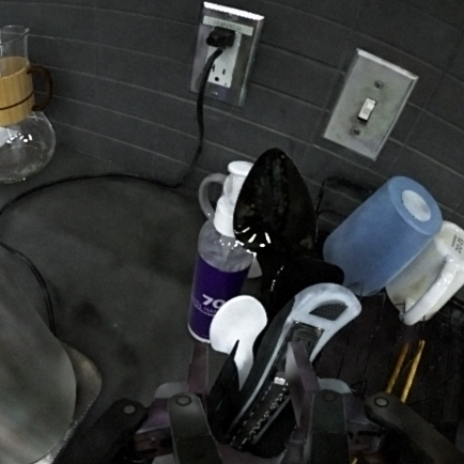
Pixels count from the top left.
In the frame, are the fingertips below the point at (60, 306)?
Yes.

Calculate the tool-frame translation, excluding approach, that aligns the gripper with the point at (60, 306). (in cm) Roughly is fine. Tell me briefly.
The gripper should go 19 cm left and 8 cm down.

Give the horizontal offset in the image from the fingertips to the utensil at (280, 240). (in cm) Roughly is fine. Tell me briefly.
It comes to 3 cm right.

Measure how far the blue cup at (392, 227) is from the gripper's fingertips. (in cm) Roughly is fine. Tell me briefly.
That's about 22 cm.

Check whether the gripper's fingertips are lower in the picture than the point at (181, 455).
No.

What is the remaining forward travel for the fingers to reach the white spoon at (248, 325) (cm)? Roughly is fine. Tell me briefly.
Something like 6 cm.

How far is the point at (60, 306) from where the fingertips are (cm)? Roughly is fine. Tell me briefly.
29 cm in a straight line.

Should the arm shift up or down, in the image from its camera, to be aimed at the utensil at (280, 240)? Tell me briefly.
Go up.

